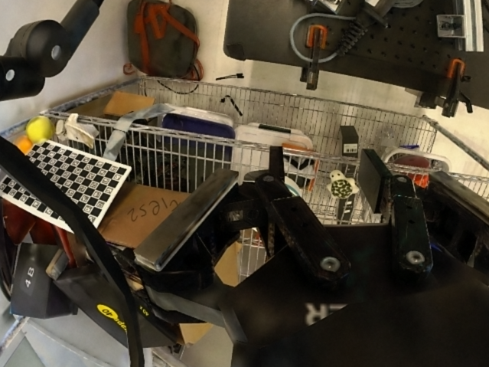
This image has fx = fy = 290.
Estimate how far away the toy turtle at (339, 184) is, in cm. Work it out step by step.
Actual size ≈ 5.6 cm
Opposite edges: (328, 190), (352, 178)
Size in the image = √((352 - 328)² + (190 - 178)²) = 27 px
Depth = focal length × actual size / size in the image = 290 × 5.6 / 27 = 60.1 cm
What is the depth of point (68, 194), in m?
0.483
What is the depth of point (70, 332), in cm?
56.4
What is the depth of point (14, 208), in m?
0.448
